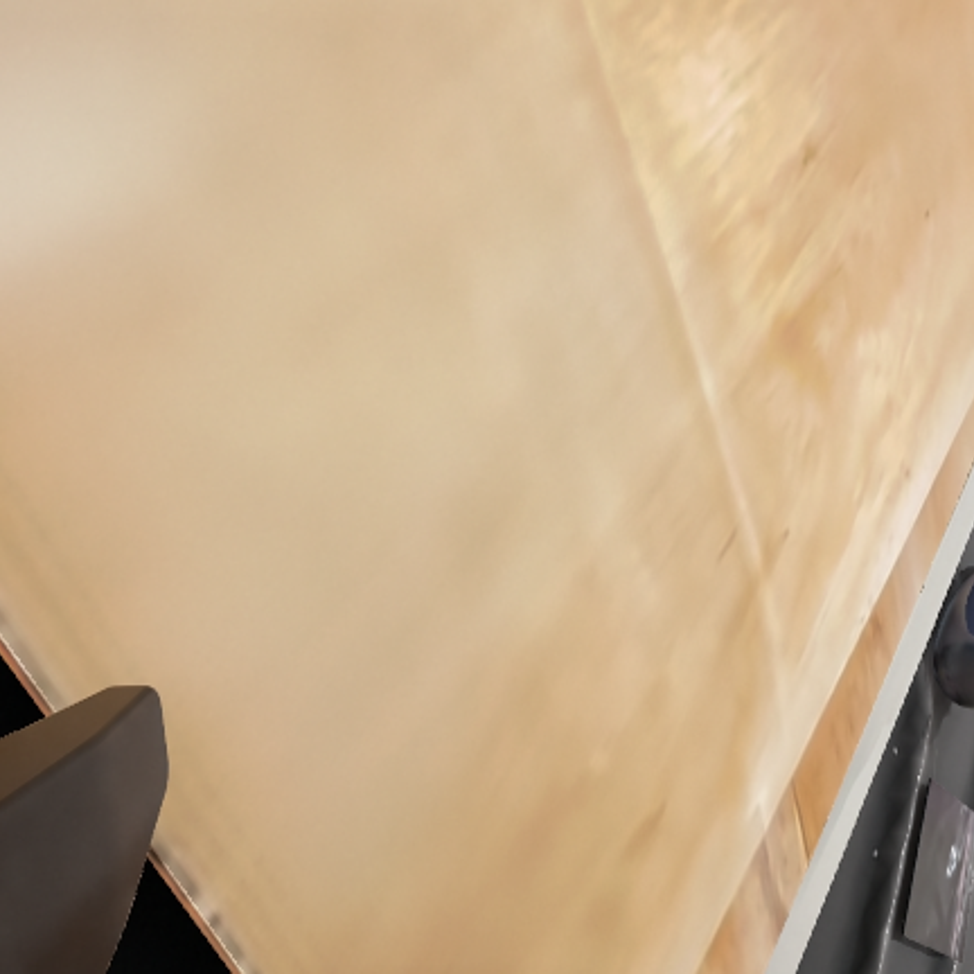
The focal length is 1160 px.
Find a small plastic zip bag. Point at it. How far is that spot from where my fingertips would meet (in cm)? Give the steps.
Where the fingertips would meet: pixel (625, 730), depth ≈ 11.1 cm
Small plastic zip bag: pixel (936, 848), depth ≈ 52.8 cm
Forward = object depth - fingertip depth = 52.8 - 11.1 = 41.7 cm
Right of the fingertips ≈ 15.3 cm
Down from the fingertips ≈ 14.2 cm
Straight-line distance = √(forward² + right² + down²) = √(41.7² + 15.3² + 14.2²) = 46.6 cm
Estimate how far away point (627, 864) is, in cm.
26.1
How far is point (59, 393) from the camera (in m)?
0.14
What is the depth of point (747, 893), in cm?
31.6
